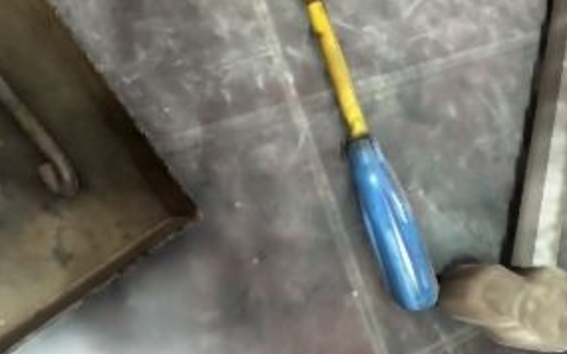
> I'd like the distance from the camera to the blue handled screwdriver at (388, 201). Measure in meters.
0.234 m
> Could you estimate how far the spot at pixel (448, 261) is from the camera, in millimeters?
272 mm
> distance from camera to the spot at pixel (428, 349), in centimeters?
25.2 cm
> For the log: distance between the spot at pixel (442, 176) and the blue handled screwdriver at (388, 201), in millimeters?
64 mm
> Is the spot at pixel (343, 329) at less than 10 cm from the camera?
no
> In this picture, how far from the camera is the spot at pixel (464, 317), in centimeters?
25.0 cm
